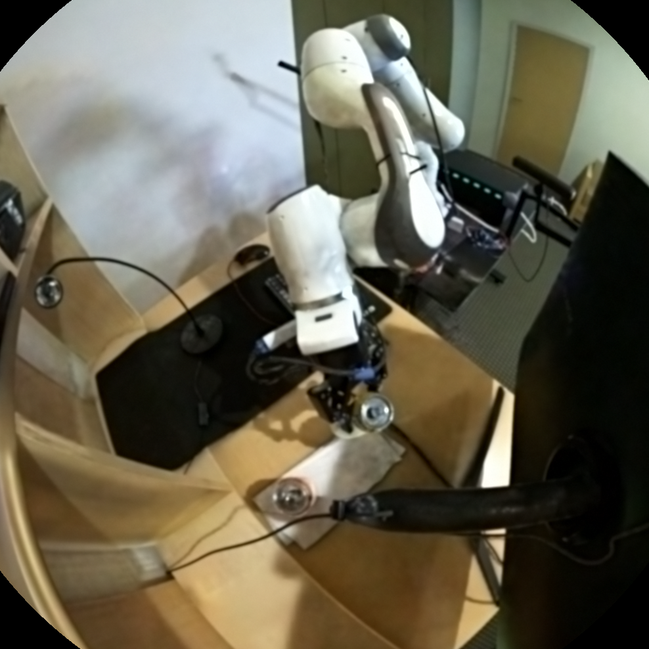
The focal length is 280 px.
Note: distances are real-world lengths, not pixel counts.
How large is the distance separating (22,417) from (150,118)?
102.4 cm

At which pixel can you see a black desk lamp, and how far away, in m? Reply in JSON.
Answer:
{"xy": [197, 339], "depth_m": 0.677}

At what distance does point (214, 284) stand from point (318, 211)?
0.62m

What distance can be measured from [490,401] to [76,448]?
0.71m

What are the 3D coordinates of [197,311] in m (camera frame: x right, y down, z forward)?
(-0.370, -0.039, 0.760)

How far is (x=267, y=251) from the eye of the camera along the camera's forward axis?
862 mm

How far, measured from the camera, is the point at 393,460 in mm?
496

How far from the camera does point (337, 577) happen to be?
374 millimetres

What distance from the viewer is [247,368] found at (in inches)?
14.84

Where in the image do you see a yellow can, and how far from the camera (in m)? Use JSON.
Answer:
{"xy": [371, 408], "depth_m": 0.401}

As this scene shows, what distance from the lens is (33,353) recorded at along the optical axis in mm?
442

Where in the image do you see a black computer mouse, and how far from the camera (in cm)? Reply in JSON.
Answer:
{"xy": [246, 253], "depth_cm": 84.1}

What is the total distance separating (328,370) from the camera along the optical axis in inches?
11.13

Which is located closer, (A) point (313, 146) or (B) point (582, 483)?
(B) point (582, 483)

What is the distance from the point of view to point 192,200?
98.7 centimetres

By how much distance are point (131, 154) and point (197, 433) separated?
93.7 cm

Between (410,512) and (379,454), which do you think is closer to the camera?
(410,512)

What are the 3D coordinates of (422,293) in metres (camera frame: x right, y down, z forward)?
(0.627, -0.199, 1.721)

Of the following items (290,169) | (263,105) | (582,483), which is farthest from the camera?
(290,169)

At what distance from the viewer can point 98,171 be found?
2.074ft
